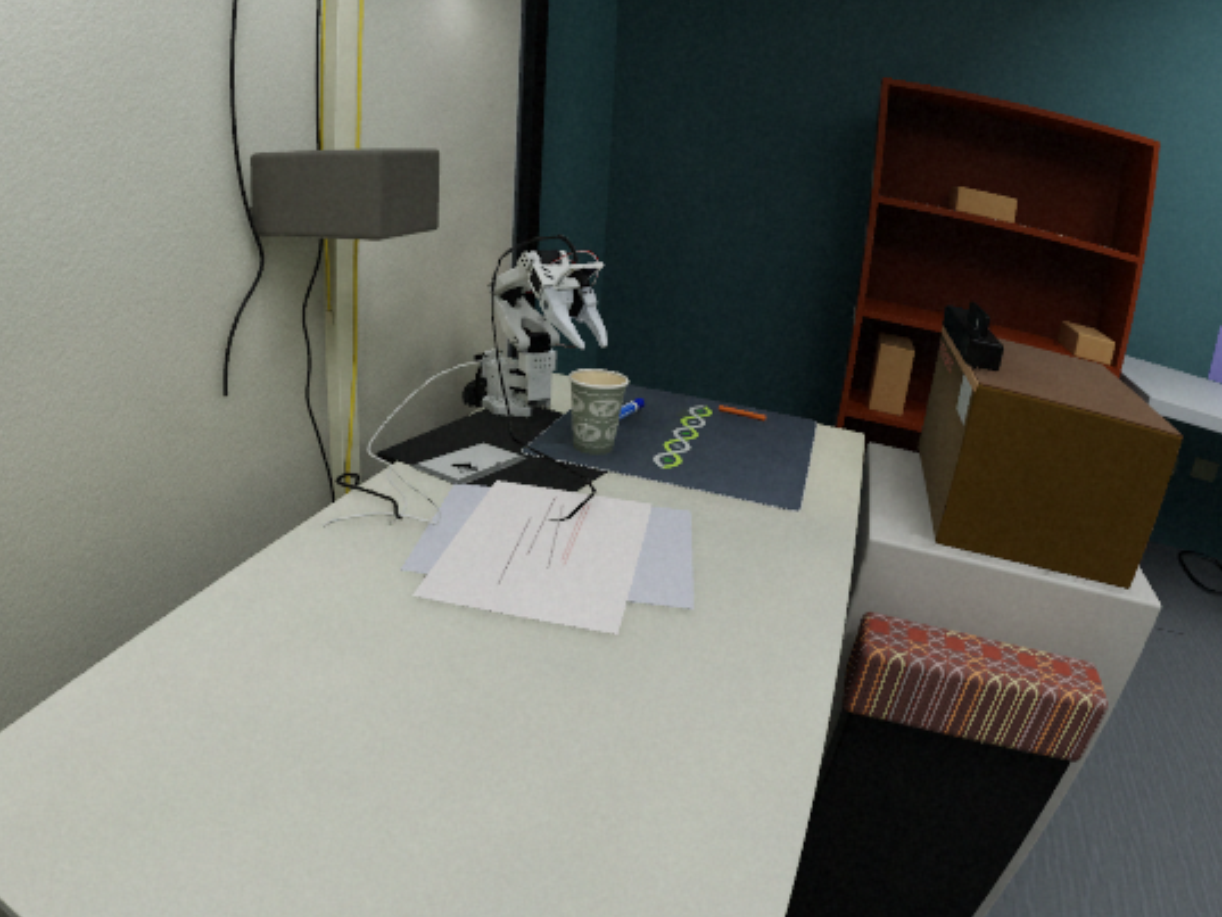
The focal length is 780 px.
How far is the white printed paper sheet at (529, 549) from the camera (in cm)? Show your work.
True span ≈ 19.4 cm
Edges: (455, 536), (634, 569)
Span in pixels = sqrt((634 - 455)^2 + (569 - 536)^2) = 182 px
Depth = focal length * true span / span in pixels = 780 * 19.4 / 182 = 83.1 cm
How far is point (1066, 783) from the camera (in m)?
0.902
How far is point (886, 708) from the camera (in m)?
0.887
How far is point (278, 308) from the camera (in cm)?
86.1
